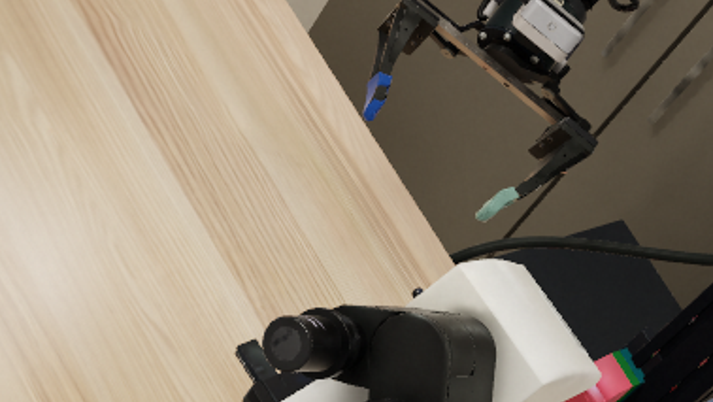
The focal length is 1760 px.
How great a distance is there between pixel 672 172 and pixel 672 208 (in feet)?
0.142

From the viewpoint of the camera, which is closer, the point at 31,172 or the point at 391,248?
the point at 31,172

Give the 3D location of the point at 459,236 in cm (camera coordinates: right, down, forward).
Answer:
(13.8, 4.8, 237.1)

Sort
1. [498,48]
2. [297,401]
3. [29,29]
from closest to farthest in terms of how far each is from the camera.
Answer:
[297,401] → [498,48] → [29,29]

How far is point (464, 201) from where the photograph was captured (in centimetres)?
234.8

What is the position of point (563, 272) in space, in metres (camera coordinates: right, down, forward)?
(0.214, 0.074, 1.828)

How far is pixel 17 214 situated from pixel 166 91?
0.192 metres

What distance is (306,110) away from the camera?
148.3 centimetres

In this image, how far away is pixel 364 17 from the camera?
2434 millimetres

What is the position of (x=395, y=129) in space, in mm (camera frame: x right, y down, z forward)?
(53, -99, 2431)

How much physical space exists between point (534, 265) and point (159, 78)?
54.2 cm

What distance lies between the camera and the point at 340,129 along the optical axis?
148.7 centimetres

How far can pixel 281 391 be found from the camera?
1.065 meters

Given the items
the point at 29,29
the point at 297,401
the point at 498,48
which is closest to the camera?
the point at 297,401

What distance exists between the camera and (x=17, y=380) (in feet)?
3.976

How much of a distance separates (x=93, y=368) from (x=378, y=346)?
1.274 feet

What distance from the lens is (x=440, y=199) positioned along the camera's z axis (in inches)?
93.94

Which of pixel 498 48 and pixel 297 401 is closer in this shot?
pixel 297 401

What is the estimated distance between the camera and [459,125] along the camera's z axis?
232.7cm

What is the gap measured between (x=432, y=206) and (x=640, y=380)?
1022 millimetres

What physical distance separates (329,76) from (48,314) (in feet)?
1.246

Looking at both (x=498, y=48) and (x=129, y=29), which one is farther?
(x=129, y=29)

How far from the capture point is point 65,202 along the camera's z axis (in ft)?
4.323
